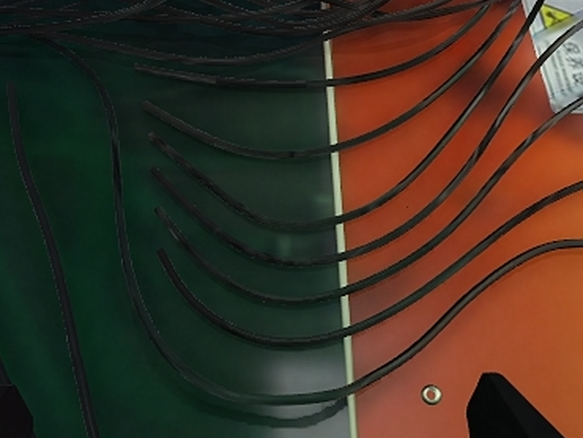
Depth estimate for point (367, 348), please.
~0.206 m
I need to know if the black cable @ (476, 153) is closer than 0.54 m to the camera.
yes
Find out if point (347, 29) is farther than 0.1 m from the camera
yes
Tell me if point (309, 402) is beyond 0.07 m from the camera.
yes
